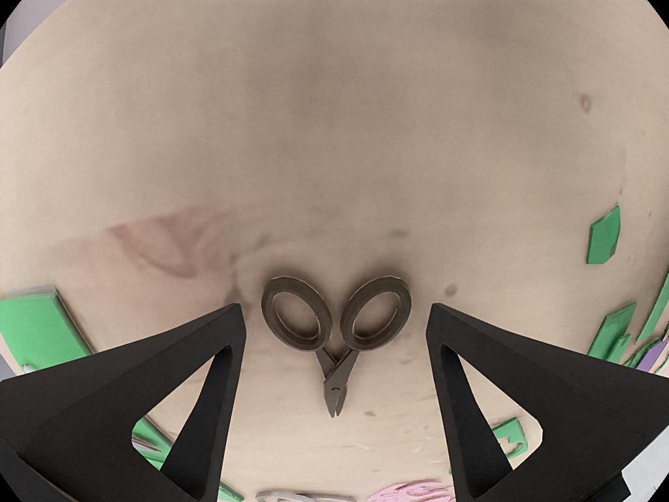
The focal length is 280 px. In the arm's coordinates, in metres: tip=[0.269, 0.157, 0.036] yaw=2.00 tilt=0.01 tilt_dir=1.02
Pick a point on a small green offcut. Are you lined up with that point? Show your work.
Small green offcut: at (607, 240)
Where the gripper would land: (336, 306)
Gap right in the image: about 0.129 m
Gap up in the image: about 0.028 m
Image right, in the arm's axes = (cos(yaw), sin(yaw)) = (cos(2.00), sin(2.00)) = (-0.416, 0.909)
Image up, in the arm's axes = (-sin(yaw), cos(yaw)) = (-0.909, -0.416)
Move = gap right * image right + gap up * image up = 0.129 * (-0.416, 0.909) + 0.028 * (-0.909, -0.416) = (-0.079, 0.106) m
Target = tip + move = (0.269, 0.157) + (-0.079, 0.106) = (0.190, 0.263) m
Length of the move = sqrt((-0.079)^2 + 0.106^2) = 0.132 m
Lined up (within 0.02 m)? 0.132 >= 0.02, so no
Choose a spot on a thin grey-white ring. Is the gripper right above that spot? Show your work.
Thin grey-white ring: at (259, 495)
Where the gripper would land: (336, 306)
Gap right in the image: about -0.077 m
Gap up in the image: about -0.247 m
Image right, in the arm's axes = (cos(yaw), sin(yaw)) = (cos(2.00), sin(2.00)) = (-0.416, 0.909)
Image up, in the arm's axes = (-sin(yaw), cos(yaw)) = (-0.909, -0.416)
Move = gap right * image right + gap up * image up = -0.077 * (-0.416, 0.909) + (-0.247) * (-0.909, -0.416) = (0.257, 0.033) m
Target = tip + move = (0.269, 0.157) + (0.257, 0.033) = (0.526, 0.190) m
Length of the move = sqrt(0.257^2 + 0.033^2) = 0.259 m
Lined up (within 0.02 m)? 0.259 >= 0.02, so no
